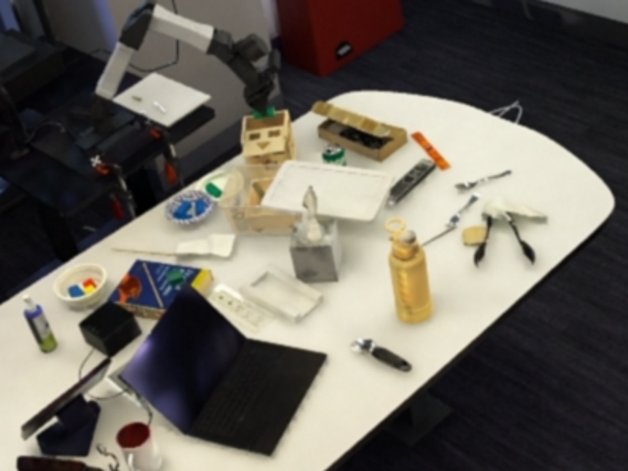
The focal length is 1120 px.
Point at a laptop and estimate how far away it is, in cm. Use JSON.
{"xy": [211, 387], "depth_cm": 278.4}
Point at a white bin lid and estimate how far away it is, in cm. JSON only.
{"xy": [337, 186], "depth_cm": 309.7}
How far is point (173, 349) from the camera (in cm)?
275.6
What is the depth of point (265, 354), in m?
2.836
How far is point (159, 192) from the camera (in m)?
4.816
